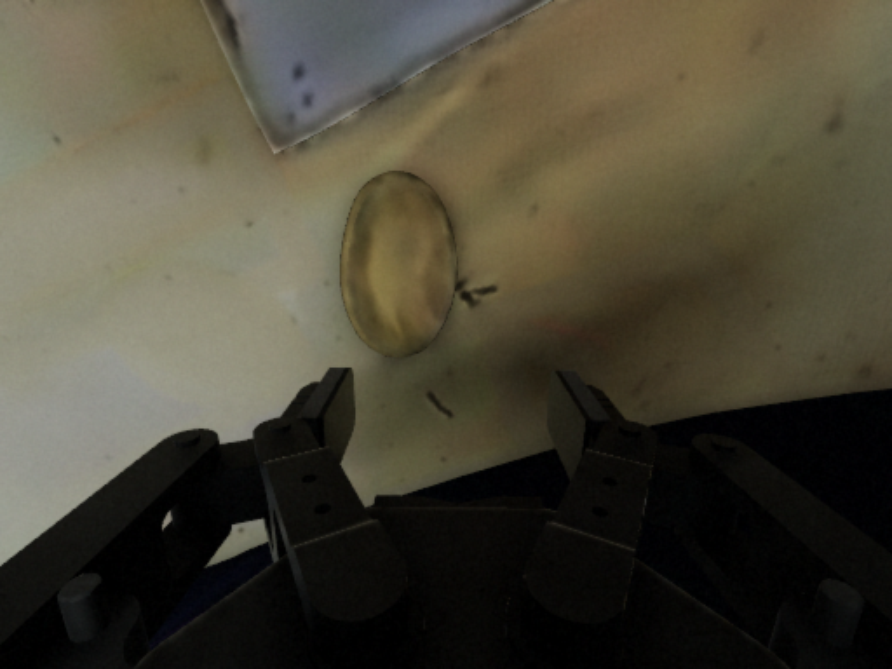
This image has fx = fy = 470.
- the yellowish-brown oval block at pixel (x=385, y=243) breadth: 0.047 m.
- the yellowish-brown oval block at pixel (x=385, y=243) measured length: 0.075 m.
